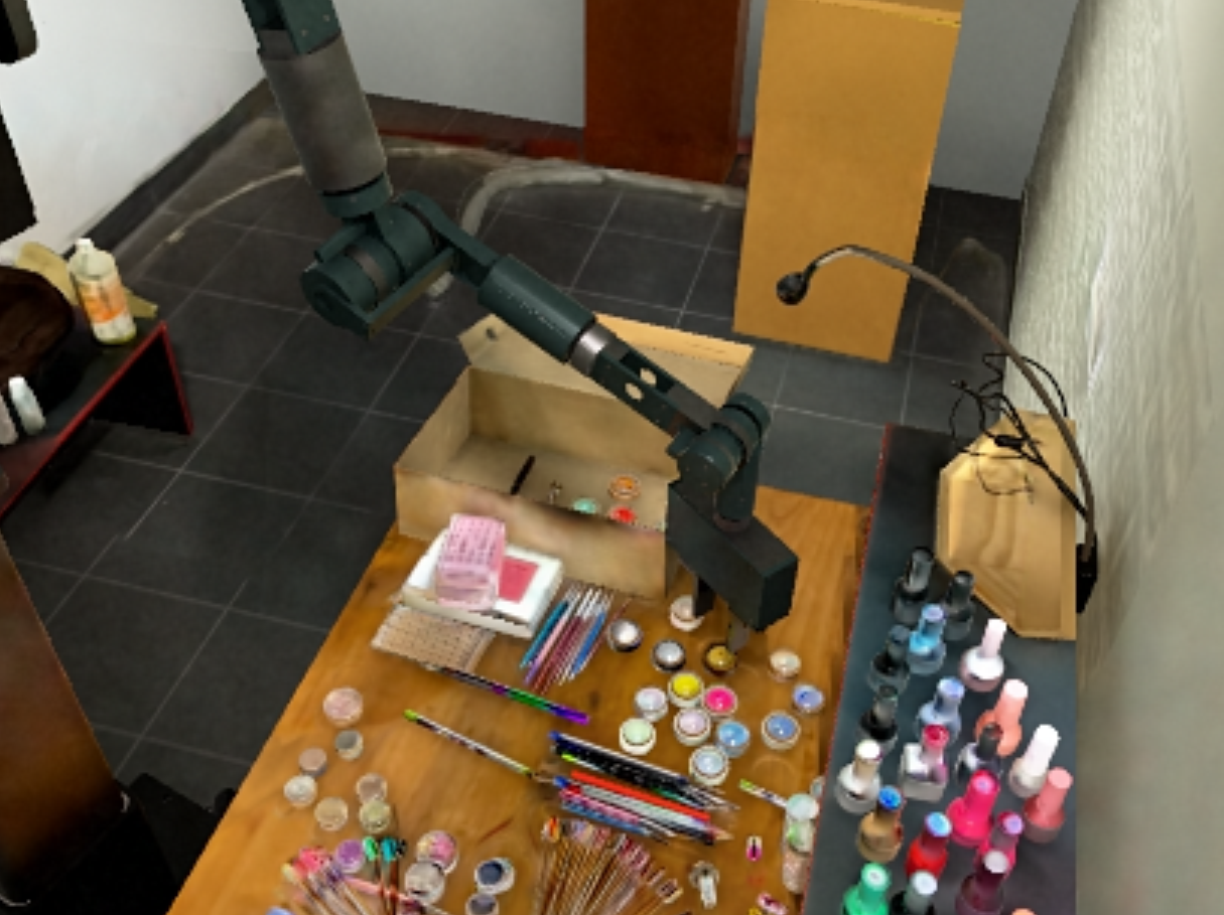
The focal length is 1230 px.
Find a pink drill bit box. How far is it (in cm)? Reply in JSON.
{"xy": [482, 560], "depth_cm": 133.0}
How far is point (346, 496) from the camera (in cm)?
258.7
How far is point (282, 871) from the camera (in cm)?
111.6
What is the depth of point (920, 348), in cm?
307.0
